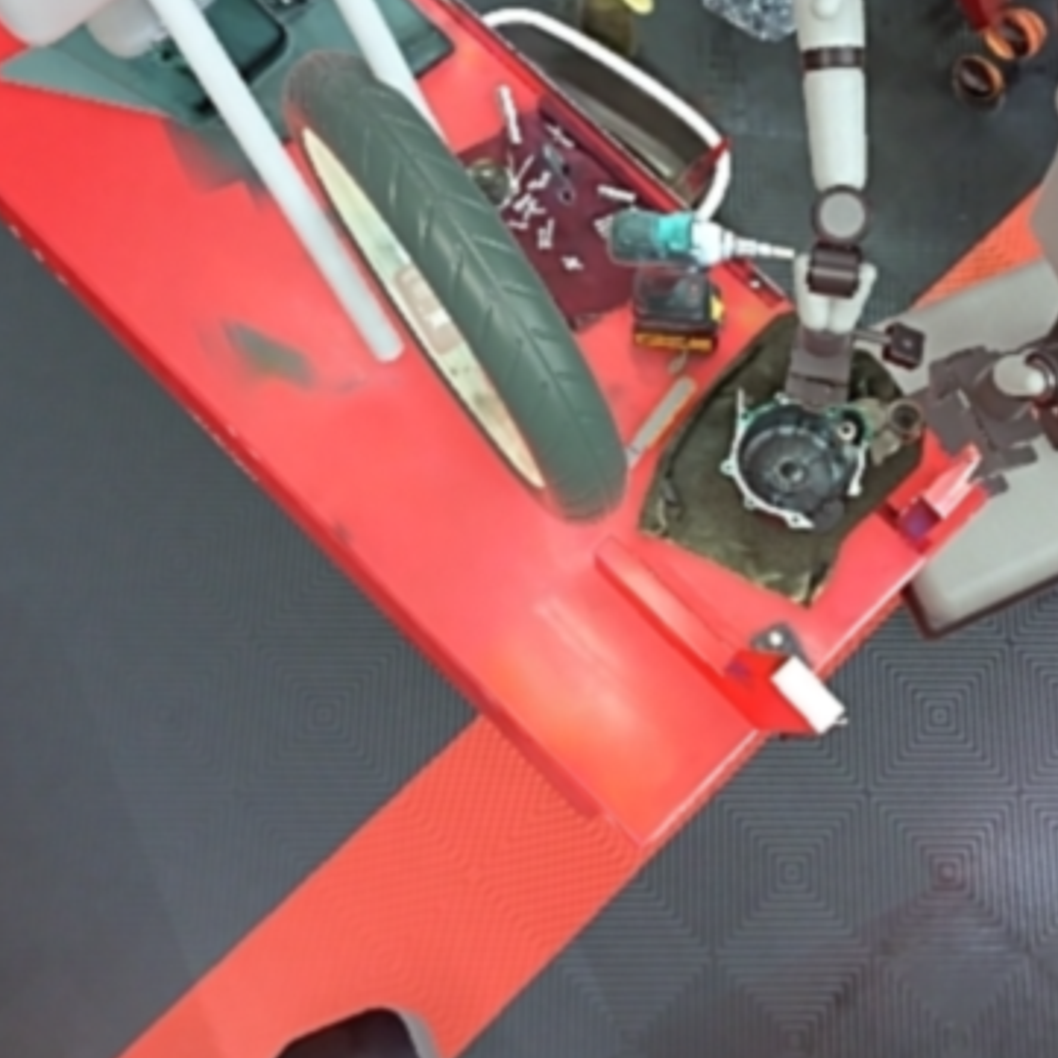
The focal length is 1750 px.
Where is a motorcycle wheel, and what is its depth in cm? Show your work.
Location: (347, 127)
Edges: (307, 56), (613, 515)
Apparent span = sqrt((613 - 307)**2 + (515 - 56)**2) = 552 px
True span ~ 54.7 cm
Distance = focal length * true span / apparent span = 1750 * 54.7 / 552 = 173.4 cm
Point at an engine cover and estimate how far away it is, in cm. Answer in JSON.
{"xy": [810, 476], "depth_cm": 213.5}
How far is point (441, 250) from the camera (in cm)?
160.0
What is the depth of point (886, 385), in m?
2.194
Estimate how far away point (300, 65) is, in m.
1.757
